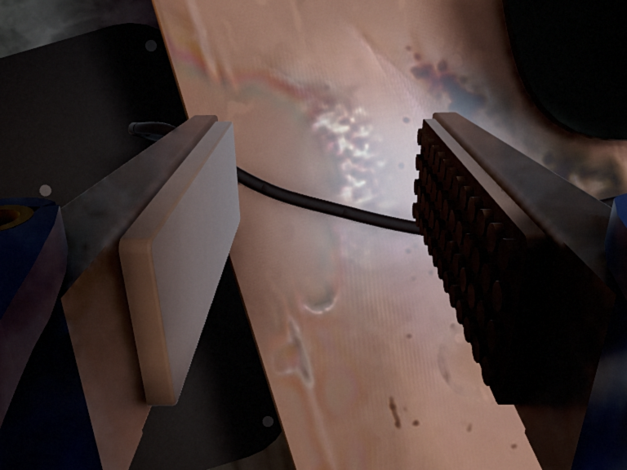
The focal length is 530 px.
What is the fingertip distance to the black power cord seen at (x=260, y=184)? Answer: 162 mm.
how far till the fingertips are even with point (x=590, y=38) Answer: 170 mm.
Determine how far the end effector tips are from point (x=390, y=442). Answer: 215 mm.
how far left right up down to get on point (x=590, y=38) Answer: Right by 128 mm, up by 12 mm.
Compute the lateral displacement of point (x=269, y=161) from the center of the fingertips. Answer: Left by 26 mm.
How far ahead of the fingertips, in the direction they point, is point (x=269, y=161)? Answer: 161 mm.
